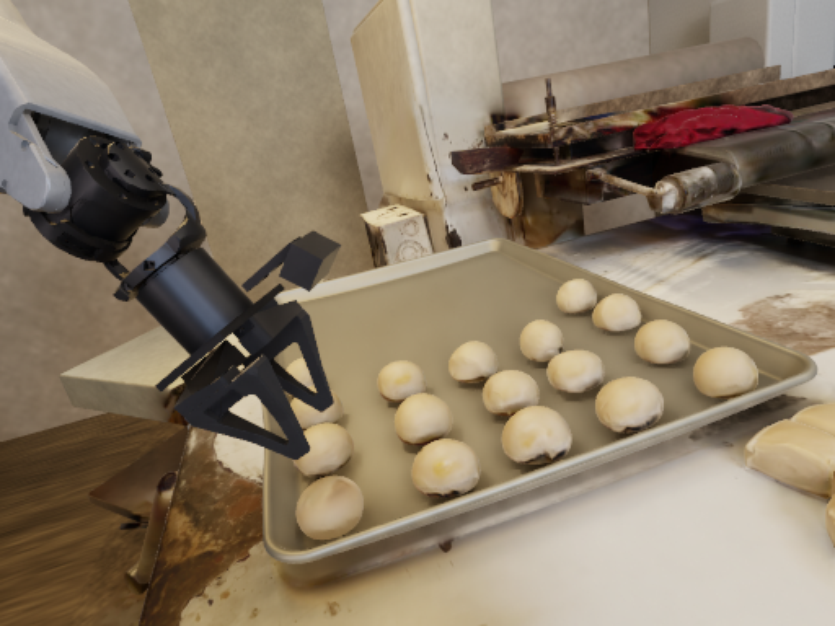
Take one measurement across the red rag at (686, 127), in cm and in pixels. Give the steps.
Actual size: about 24.1 cm
Opposite edges: (633, 139), (779, 107)
Size in the image = sqrt((779 - 633)^2 + (139 - 107)^2) = 149 px
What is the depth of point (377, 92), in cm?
125.1
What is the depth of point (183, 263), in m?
0.36
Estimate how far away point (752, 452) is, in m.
0.39
